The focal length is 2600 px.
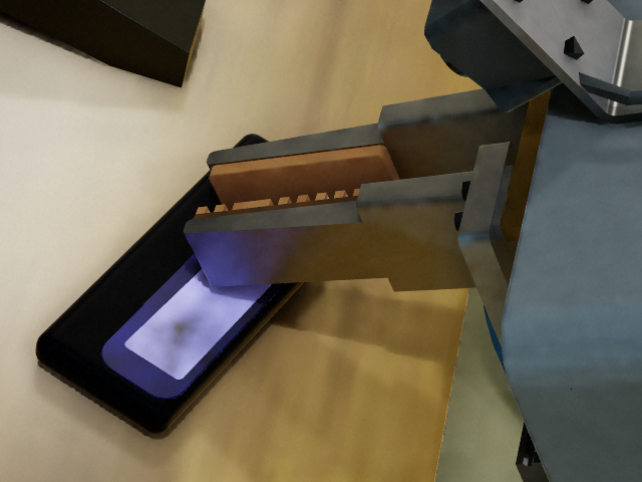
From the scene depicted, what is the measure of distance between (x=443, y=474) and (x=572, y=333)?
660 millimetres

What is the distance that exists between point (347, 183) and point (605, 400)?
0.327 ft

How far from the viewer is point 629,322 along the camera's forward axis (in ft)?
1.436

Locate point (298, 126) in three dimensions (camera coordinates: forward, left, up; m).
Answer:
(0.582, 0.005, 0.026)

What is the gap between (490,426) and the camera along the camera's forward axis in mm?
1118

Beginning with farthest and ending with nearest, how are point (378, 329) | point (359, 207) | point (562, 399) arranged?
point (378, 329) > point (359, 207) > point (562, 399)

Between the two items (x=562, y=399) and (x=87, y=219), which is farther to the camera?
(x=87, y=219)

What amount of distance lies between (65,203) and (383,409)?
0.082 metres

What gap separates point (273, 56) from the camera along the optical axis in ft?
1.952

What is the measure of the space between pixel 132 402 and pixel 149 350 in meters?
0.013

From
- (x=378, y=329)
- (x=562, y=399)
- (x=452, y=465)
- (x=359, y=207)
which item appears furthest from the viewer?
(x=452, y=465)

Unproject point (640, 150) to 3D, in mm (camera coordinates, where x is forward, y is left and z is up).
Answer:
(467, -57, 16)

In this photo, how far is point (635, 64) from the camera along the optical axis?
482mm

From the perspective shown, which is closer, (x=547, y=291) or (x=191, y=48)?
(x=547, y=291)

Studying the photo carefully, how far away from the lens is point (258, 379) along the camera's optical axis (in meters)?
0.531

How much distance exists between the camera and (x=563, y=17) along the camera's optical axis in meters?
0.475

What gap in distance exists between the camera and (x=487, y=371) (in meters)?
1.139

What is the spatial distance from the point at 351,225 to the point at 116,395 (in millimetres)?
57

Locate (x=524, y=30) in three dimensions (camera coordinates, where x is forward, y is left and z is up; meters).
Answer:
(0.463, -0.036, 0.037)

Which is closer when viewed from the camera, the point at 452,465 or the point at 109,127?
the point at 109,127

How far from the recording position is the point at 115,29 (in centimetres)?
57.6

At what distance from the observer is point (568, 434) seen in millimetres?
453

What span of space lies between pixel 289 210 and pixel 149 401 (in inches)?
1.83
